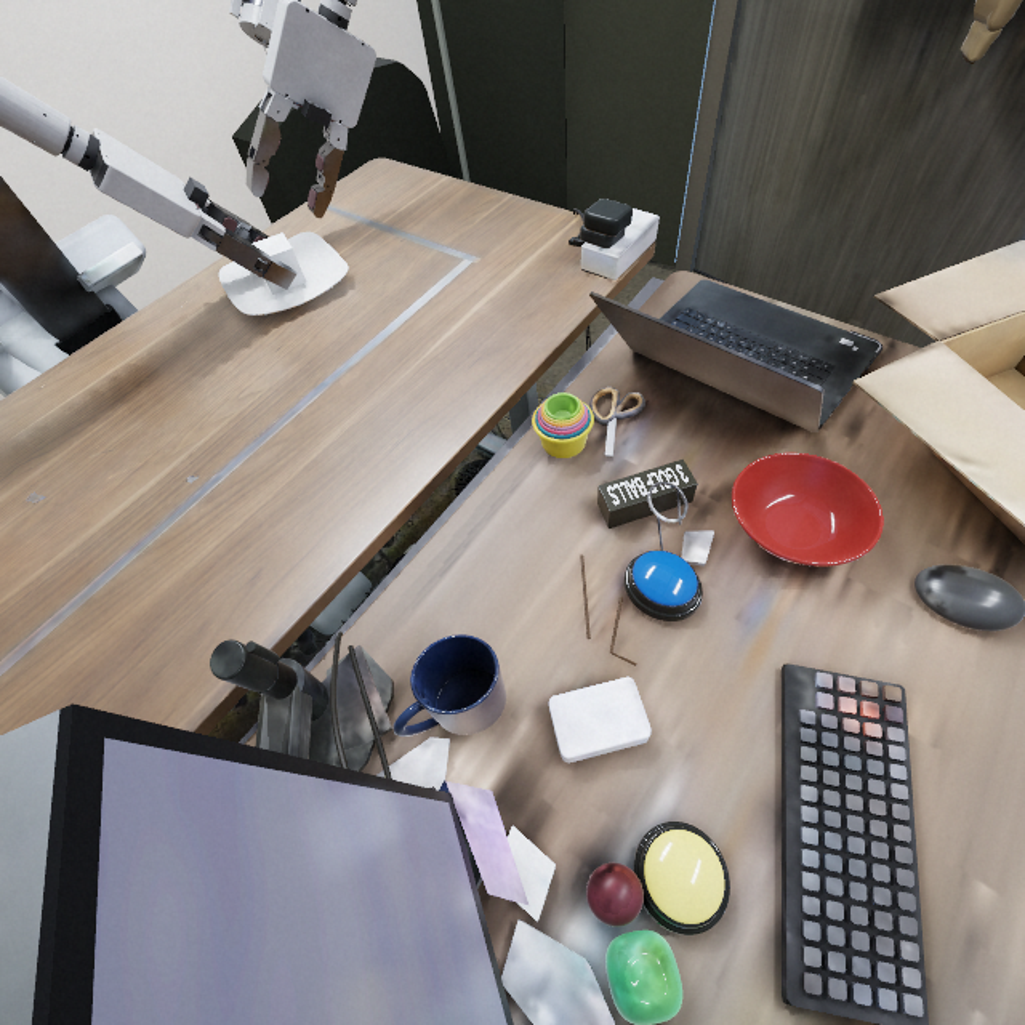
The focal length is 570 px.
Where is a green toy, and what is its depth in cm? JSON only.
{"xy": [655, 968], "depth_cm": 44.6}
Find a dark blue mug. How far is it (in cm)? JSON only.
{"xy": [458, 700], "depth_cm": 63.3}
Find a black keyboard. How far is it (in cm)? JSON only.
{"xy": [854, 964], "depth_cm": 46.7}
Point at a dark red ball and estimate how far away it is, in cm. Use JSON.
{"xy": [602, 894], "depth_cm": 49.3}
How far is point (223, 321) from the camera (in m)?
1.01
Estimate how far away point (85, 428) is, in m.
0.89
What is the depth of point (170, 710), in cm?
61.5
